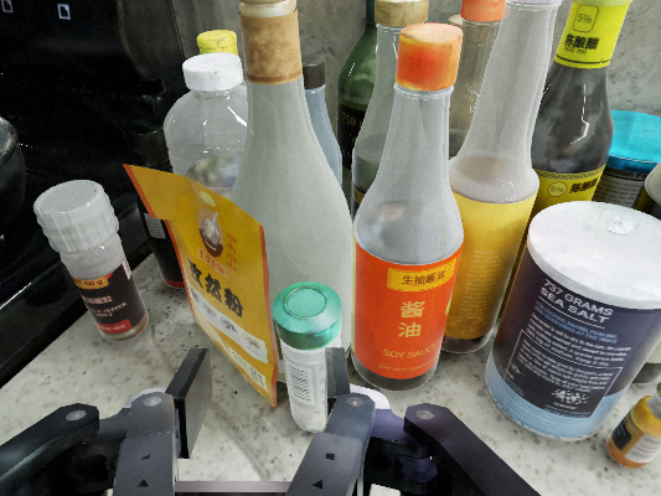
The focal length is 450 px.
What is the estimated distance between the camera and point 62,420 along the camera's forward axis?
11.5 centimetres

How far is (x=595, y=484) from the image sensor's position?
29.4 centimetres

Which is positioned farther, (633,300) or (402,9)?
(402,9)

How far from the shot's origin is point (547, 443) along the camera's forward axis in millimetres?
314

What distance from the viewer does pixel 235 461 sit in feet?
1.00

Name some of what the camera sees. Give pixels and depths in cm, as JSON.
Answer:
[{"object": "cylindrical container", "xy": [614, 269], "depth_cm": 24.4}, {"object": "small spice jar", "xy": [108, 268], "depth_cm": 33.4}, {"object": "bottle", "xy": [413, 180], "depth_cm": 24.2}, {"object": "yellow seasoning bag", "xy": [231, 280], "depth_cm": 28.7}]

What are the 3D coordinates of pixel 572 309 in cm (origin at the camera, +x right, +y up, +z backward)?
(12.9, -3.3, -24.7)

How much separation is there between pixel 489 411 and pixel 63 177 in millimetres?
482

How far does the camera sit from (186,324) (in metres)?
0.40

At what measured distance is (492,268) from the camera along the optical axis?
1.019 ft

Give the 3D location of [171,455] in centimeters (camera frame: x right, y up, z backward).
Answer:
(-3.5, -4.6, -9.7)

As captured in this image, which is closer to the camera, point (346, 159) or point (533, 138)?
point (533, 138)

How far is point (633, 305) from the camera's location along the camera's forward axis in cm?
23.0

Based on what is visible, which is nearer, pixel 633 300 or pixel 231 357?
pixel 633 300

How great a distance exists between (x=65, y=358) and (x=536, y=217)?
37.8 cm

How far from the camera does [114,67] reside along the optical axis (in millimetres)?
417

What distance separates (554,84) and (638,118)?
0.13 m

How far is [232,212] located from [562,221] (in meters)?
0.20
